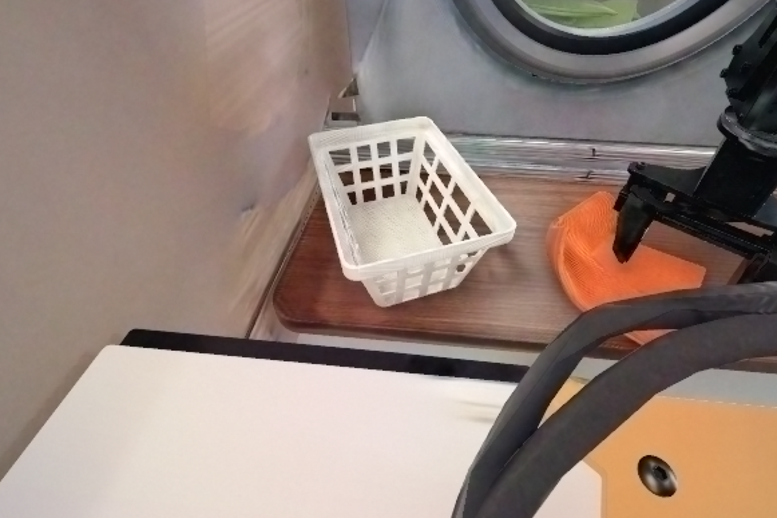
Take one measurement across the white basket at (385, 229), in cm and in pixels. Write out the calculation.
Physical size: about 10.1 cm
Opposite edges: (330, 225), (484, 184)
Size in pixels = sqrt((484 - 330)^2 + (225 - 184)^2) = 159 px
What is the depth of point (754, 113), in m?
0.17
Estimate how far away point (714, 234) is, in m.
0.22
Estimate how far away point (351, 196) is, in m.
0.34
